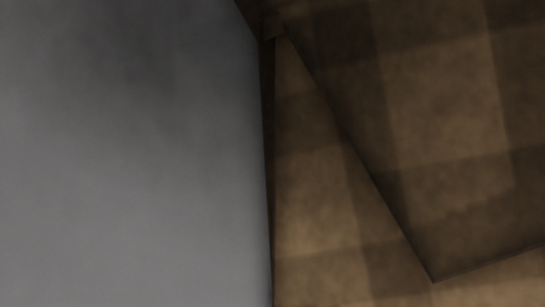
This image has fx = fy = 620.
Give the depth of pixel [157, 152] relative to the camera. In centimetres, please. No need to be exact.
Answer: Roughly 18 centimetres.
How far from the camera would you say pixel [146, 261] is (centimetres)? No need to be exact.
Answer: 18 centimetres.
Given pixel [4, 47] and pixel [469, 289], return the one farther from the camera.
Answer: That would be pixel [4, 47].
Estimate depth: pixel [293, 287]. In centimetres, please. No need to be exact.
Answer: Roughly 16 centimetres from the viewpoint.
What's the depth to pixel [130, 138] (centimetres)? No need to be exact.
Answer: I'd say 18 centimetres.
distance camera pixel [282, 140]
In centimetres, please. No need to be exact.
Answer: I'd estimate 16 centimetres.
